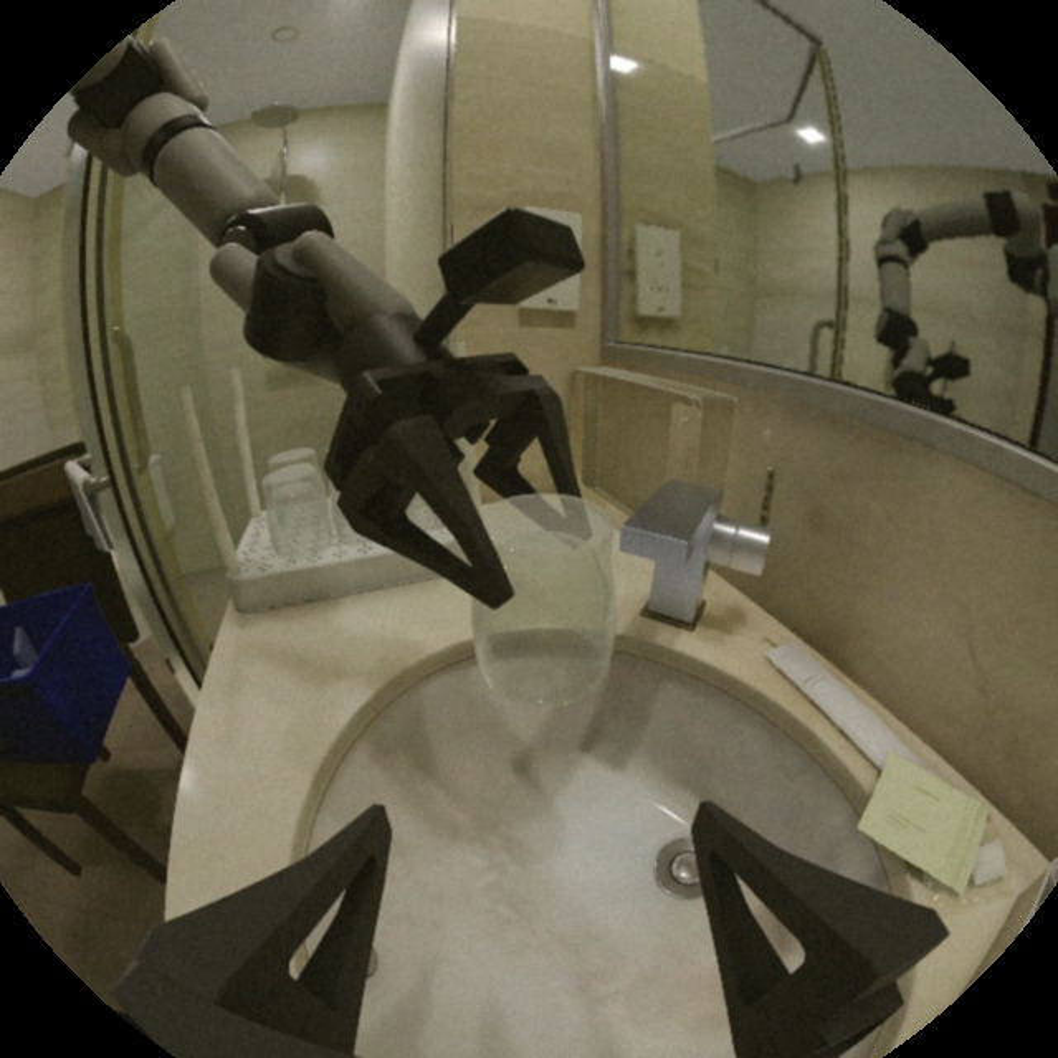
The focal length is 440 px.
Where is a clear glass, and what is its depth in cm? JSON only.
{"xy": [574, 549], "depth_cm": 16.4}
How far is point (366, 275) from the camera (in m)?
0.183
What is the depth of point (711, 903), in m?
0.079
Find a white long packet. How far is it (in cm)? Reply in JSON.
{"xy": [814, 688], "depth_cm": 28.0}
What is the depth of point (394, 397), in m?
0.174
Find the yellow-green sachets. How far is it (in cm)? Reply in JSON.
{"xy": [936, 812], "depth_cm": 14.8}
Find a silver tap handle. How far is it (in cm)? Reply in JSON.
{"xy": [731, 549], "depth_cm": 32.5}
